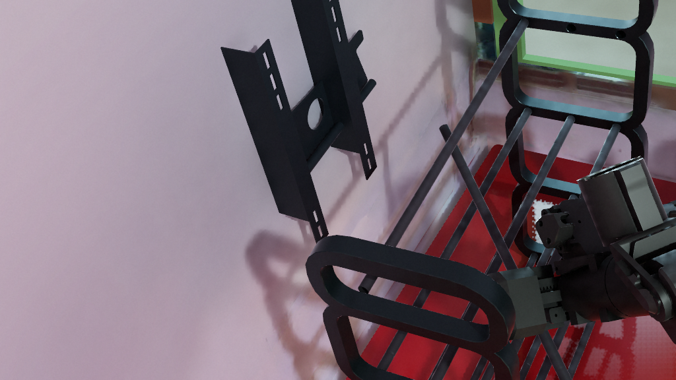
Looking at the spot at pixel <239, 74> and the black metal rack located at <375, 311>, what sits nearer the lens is the black metal rack located at <375, 311>.
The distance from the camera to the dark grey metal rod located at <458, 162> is 95.8 cm.
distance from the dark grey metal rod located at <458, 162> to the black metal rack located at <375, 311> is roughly 25.9 cm
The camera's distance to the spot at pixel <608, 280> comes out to 72.2 cm.
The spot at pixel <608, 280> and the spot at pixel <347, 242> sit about 22.5 cm from each other.
